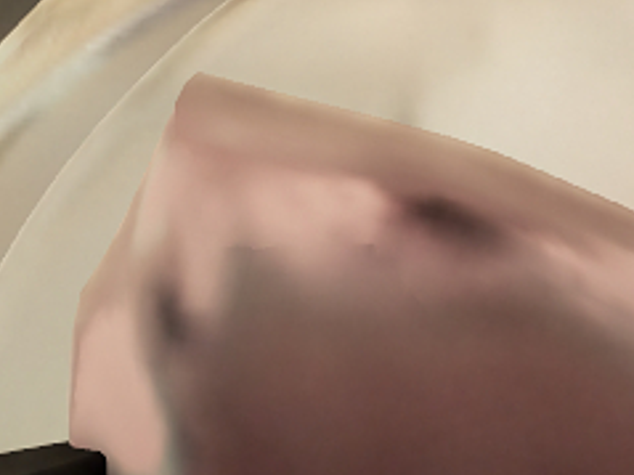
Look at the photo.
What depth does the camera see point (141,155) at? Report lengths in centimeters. about 10.4 cm
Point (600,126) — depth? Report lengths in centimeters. about 10.1 cm
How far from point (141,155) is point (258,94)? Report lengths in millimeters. about 41 mm
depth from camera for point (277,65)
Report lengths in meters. about 0.101 m
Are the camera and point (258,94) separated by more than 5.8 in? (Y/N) N
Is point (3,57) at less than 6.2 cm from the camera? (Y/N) N
